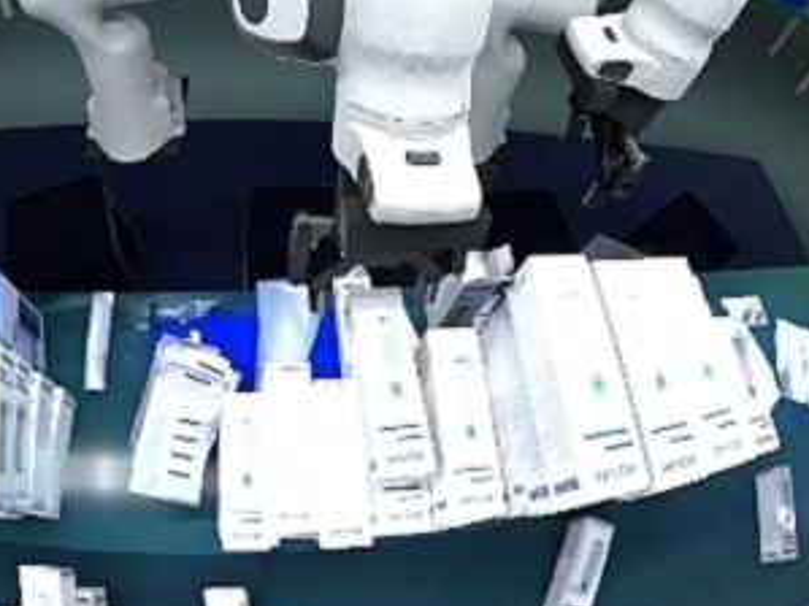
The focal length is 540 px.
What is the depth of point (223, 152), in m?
1.821
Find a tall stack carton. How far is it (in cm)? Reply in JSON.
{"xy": [466, 458], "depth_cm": 42.5}
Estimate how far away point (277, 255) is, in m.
1.146
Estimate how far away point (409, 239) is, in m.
0.326
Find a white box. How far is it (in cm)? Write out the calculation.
Position in the image: (382, 420)
Edges: (354, 389), (418, 378)
Size in the image = sqrt((418 - 354)**2 + (389 - 378)**2) = 65 px
True size ~ 5.6 cm
Distance from the camera = focal length * true size / size in the image = 540 * 5.6 / 65 = 46.5 cm
